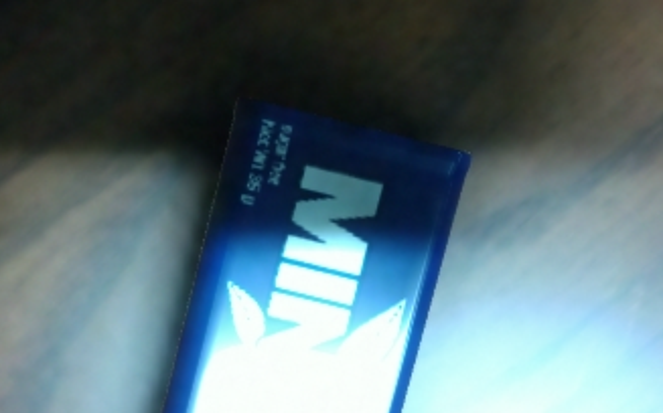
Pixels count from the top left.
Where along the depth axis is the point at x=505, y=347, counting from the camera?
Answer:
About 0.144 metres from the camera.
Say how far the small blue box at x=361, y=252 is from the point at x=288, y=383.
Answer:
0.025 metres
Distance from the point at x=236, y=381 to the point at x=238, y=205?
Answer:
Estimated: 0.029 metres.
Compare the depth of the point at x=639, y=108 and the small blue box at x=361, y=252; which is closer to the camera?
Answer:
That's the small blue box at x=361, y=252.
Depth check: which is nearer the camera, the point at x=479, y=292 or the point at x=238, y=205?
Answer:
The closer one is the point at x=238, y=205.
